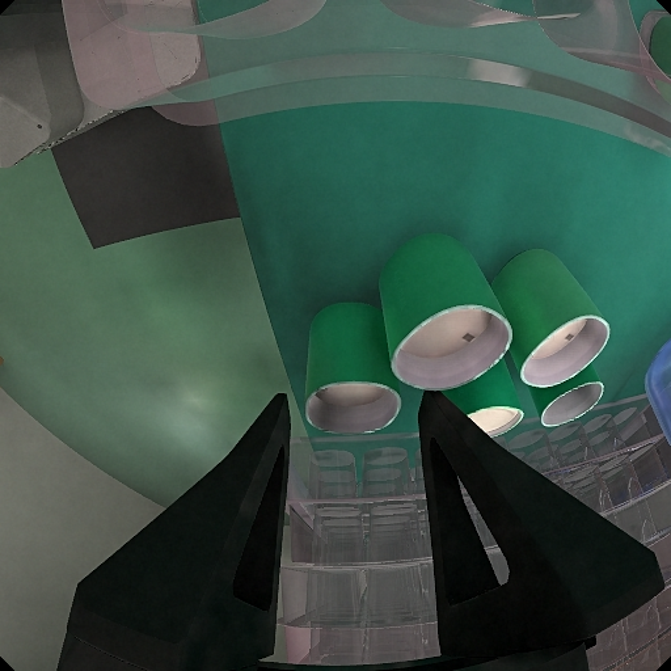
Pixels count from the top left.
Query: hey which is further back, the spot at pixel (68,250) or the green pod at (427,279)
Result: The more distant is the spot at pixel (68,250).
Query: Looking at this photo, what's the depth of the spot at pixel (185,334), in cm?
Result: 120.3 cm.
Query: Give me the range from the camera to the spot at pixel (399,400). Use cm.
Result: About 8.7 cm from the camera.
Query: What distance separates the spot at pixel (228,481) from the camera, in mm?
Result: I'd say 53 mm.
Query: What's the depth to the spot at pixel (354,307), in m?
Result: That's 0.101 m.
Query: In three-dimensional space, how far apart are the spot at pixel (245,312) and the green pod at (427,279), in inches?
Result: About 43.5 in.
